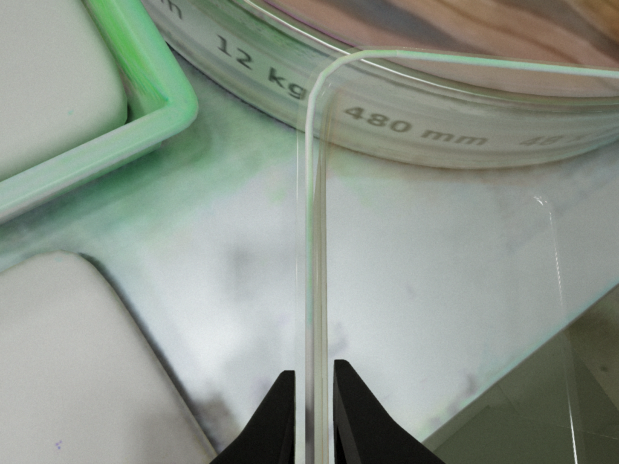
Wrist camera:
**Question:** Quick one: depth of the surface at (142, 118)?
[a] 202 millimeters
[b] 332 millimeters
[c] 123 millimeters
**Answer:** [a] 202 millimeters

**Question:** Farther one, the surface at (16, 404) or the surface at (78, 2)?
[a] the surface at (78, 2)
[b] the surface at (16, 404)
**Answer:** [a] the surface at (78, 2)

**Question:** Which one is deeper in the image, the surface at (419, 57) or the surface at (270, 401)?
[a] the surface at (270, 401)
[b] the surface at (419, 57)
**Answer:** [b] the surface at (419, 57)

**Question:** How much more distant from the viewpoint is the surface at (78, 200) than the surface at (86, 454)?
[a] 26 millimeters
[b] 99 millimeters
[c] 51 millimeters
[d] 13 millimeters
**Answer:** [c] 51 millimeters

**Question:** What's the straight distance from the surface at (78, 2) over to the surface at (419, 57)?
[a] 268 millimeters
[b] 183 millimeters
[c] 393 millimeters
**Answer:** [b] 183 millimeters

